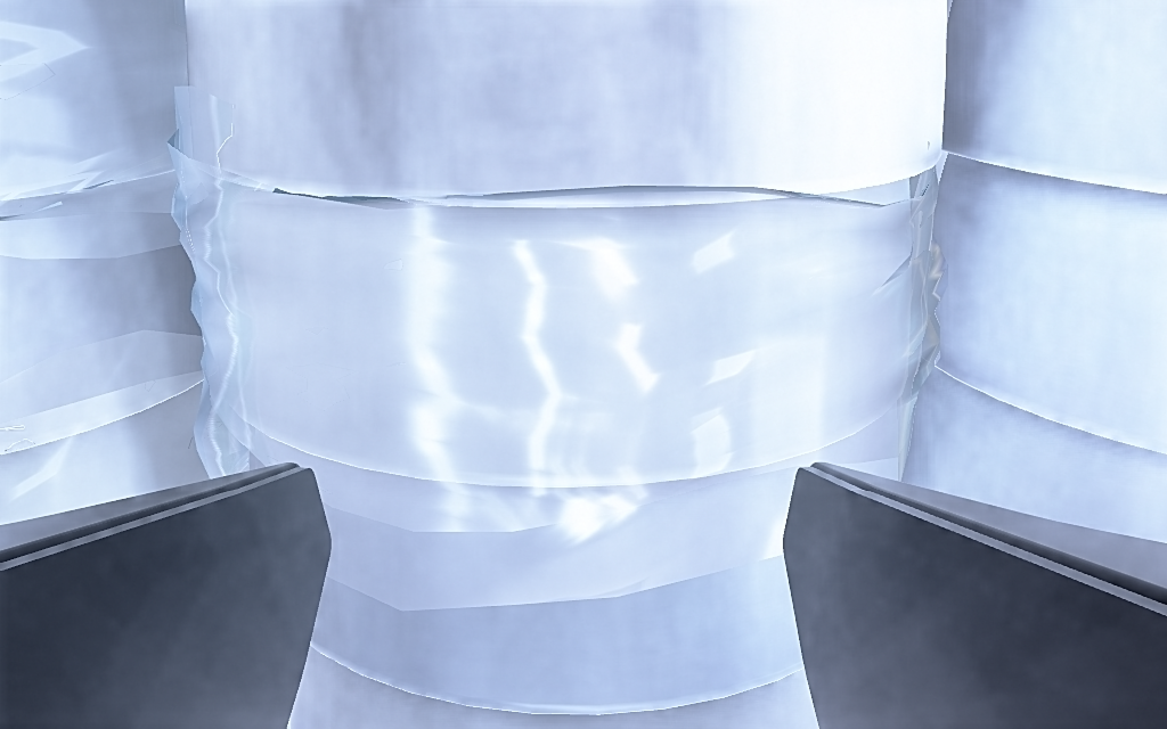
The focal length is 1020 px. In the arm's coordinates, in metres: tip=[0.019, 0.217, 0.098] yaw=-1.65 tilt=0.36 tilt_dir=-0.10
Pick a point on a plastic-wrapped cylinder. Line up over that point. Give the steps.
Plastic-wrapped cylinder: pixel (757, 327)
Going straight down, the gripper lands at: (558, 421)
Offset right in the picture ≈ 0.022 m
Offset up in the picture ≈ 0.009 m
Picture right, in the arm's axes = (cos(yaw), sin(yaw)) = (cos(-1.65), sin(-1.65)) = (-0.079, -0.997)
Picture up, in the arm's axes = (-sin(yaw), cos(yaw)) = (0.997, -0.079)
Move = offset right × picture right + offset up × picture up = 0.022 × (-0.079, -0.997) + 0.009 × (0.997, -0.079) = (0.007, -0.023) m
Goal = tip + move = (0.019, 0.217) + (0.007, -0.023) = (0.026, 0.194) m
Length of the move = √(0.007² + (-0.023)²) = 0.024 m
Lined up already (within 0.02 m)? 0.024 ≥ 0.02, so no
